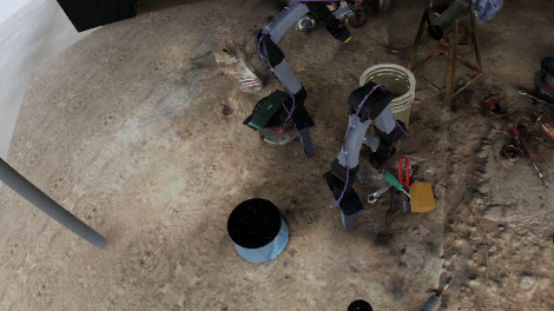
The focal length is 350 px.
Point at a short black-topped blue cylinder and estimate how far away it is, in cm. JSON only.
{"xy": [262, 237], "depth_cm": 148.7}
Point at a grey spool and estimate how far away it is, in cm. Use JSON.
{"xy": [548, 85], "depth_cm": 174.6}
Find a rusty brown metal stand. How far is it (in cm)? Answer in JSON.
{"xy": [454, 32], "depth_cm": 148.3}
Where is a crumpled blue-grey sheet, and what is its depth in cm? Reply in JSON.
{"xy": [486, 4], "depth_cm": 202.8}
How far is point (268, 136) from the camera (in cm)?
191.7
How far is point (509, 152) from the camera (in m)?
1.547
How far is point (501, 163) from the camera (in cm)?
157.4
